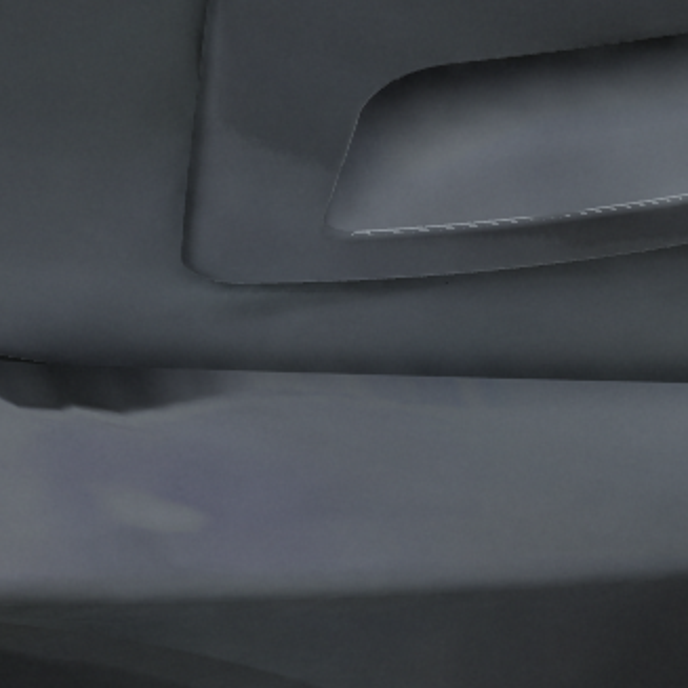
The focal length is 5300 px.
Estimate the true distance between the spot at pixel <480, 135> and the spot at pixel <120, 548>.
7.2 centimeters
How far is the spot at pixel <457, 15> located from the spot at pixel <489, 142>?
5.0 centimeters
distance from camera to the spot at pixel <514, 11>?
65.0 centimeters
